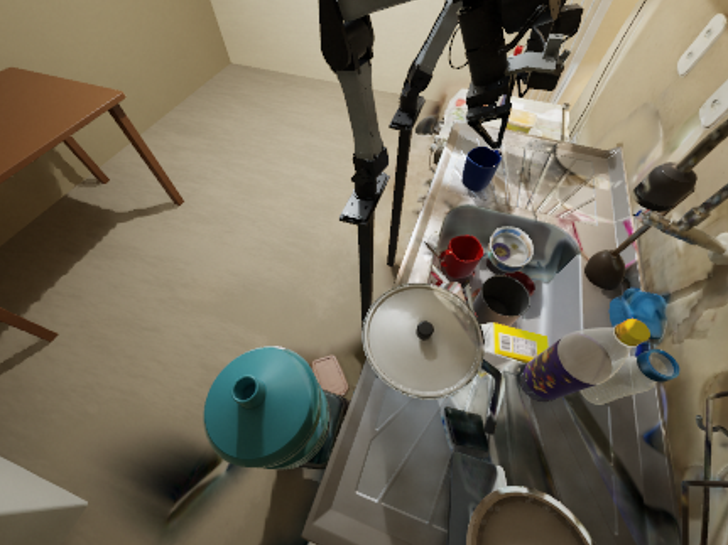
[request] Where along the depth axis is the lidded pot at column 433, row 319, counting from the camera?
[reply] ~19.9 in
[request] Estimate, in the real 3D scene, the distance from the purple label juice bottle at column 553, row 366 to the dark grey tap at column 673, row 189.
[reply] ~11.9 in
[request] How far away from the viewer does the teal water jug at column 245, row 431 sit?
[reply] ~27.5 in
